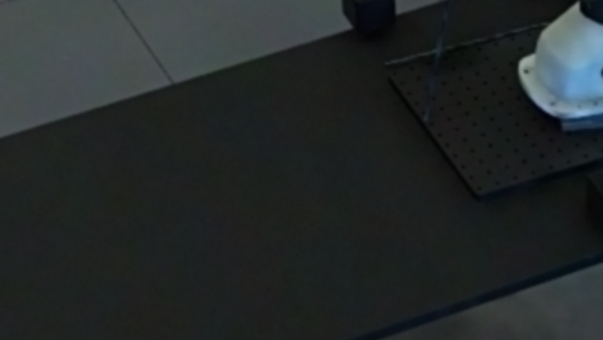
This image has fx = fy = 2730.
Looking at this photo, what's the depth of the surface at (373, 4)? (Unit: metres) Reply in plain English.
In this image, the depth of the surface at (373, 4) is roughly 3.79 m.
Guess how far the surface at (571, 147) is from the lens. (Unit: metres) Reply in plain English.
Relative to the camera, the surface at (571, 147) sits at a depth of 3.58 m.
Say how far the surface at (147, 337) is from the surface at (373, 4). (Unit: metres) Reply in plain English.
The vector from the surface at (147, 337) to the surface at (373, 4) has a length of 0.68 m.
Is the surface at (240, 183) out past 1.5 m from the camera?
Yes
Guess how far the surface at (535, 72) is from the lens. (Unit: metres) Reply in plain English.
Looking through the camera, the surface at (535, 72) is about 3.64 m away.
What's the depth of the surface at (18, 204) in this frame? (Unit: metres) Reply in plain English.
The camera is separated from the surface at (18, 204) by 3.58 m.
